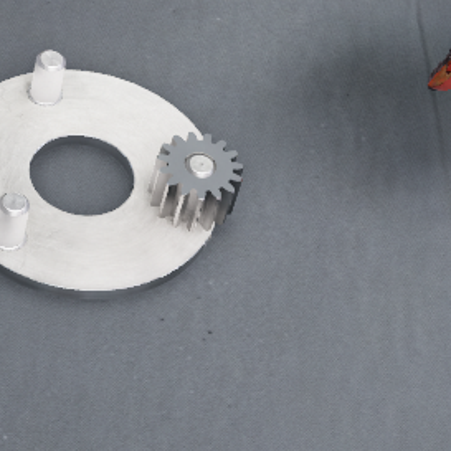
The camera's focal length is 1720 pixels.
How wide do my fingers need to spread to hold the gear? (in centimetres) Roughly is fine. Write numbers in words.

four centimetres

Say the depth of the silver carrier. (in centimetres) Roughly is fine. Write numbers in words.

eighty-three centimetres

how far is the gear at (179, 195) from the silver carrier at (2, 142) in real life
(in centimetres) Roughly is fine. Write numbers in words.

nine centimetres

